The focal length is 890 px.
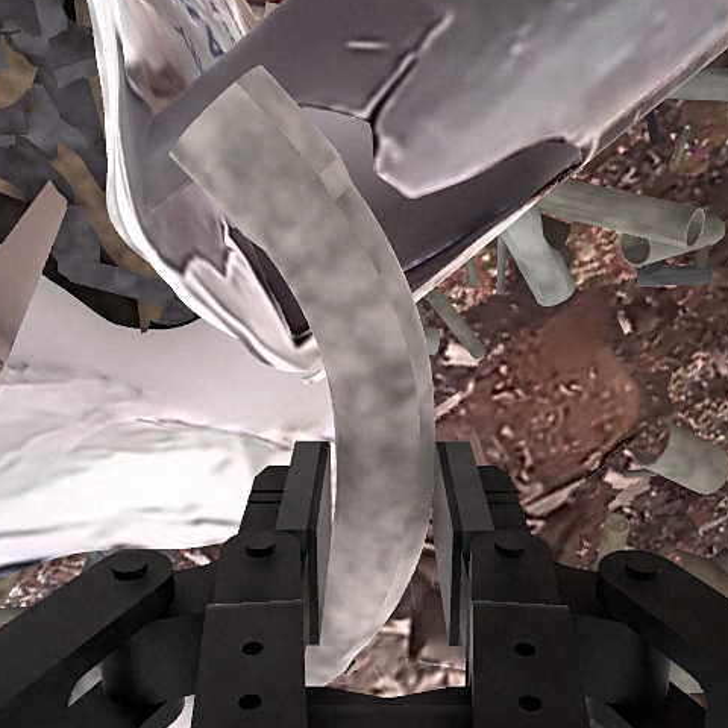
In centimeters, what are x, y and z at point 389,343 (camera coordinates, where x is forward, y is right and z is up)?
(15.8, 0.4, 0.4)

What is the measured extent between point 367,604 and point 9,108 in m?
0.39

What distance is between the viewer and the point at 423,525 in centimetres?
18.0

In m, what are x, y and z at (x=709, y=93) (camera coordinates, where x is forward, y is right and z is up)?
(0.699, 0.273, 0.214)

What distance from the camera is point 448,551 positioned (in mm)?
148

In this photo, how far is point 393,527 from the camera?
17.5 centimetres

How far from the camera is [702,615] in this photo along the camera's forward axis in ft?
0.38

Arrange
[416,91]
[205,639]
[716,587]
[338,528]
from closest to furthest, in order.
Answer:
[205,639] < [338,528] < [416,91] < [716,587]

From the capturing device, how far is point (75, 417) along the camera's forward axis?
1.437 ft

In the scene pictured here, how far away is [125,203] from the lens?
0.27 m

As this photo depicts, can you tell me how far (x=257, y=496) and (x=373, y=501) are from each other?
0.03 meters

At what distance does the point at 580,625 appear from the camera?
0.13 m

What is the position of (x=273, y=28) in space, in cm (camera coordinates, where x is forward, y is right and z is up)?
(29.4, -3.0, 11.1)

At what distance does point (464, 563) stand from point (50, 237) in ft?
1.31

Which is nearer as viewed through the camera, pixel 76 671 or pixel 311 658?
pixel 76 671

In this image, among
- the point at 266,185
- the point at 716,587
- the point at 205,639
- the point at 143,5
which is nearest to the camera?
the point at 205,639

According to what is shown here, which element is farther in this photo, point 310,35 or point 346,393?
point 310,35

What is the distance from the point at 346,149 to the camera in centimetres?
38.5

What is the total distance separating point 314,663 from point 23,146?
1.260 feet

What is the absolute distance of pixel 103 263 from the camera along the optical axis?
543 mm

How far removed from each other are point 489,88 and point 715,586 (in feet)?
2.94

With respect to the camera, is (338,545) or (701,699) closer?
(338,545)

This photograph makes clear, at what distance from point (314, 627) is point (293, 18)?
212mm
